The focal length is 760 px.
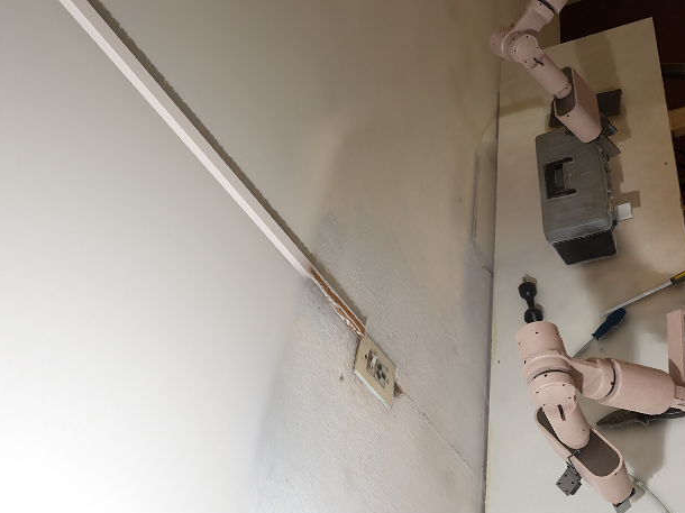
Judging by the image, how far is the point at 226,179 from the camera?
0.888 m

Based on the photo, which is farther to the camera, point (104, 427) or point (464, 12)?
point (464, 12)

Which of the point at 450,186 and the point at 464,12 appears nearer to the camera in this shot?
the point at 450,186

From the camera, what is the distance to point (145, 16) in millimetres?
833

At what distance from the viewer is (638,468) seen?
133.2 cm

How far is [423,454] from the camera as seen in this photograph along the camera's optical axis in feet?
4.069

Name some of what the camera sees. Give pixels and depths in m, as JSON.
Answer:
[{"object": "grey toolbox", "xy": [580, 208], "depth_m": 1.577}, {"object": "black electrical connector", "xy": [528, 287], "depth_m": 1.635}, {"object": "blue handled screwdriver", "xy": [608, 326], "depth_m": 1.513}]

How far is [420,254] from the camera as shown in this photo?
4.597 feet

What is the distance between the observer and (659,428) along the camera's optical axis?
1.358 m

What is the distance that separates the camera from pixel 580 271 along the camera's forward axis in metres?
1.648

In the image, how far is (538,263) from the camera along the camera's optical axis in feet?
5.622

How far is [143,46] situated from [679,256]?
119.1 centimetres

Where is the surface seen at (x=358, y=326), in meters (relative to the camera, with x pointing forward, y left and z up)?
(1.106, -0.024, -0.102)

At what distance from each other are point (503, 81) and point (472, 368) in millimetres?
999

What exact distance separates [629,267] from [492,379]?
37.3cm

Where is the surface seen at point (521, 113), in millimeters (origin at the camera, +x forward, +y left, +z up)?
(2053, -485, 386)

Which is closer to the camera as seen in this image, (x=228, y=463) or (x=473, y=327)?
(x=228, y=463)

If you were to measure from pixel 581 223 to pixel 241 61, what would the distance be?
85.8cm
